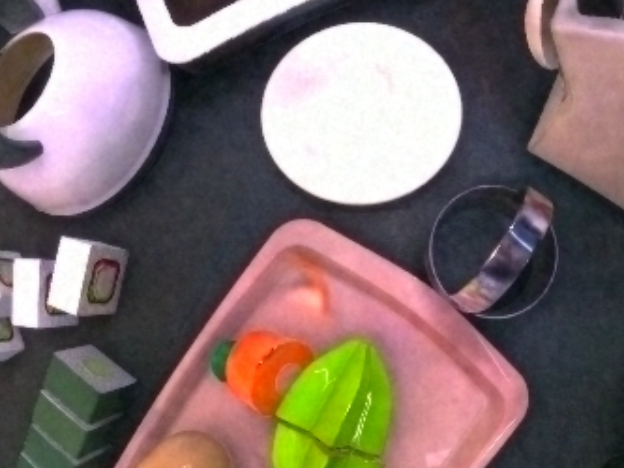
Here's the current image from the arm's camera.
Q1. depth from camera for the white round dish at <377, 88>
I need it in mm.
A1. I'd say 228 mm.

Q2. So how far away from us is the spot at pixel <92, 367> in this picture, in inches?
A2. Maybe 8.5 in.

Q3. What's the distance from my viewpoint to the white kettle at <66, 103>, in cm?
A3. Close to 19.2 cm.

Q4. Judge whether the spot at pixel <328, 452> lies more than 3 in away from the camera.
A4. Yes.

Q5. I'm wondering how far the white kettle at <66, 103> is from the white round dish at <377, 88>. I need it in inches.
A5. Looks like 6.0 in.

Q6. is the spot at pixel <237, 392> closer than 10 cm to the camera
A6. No.

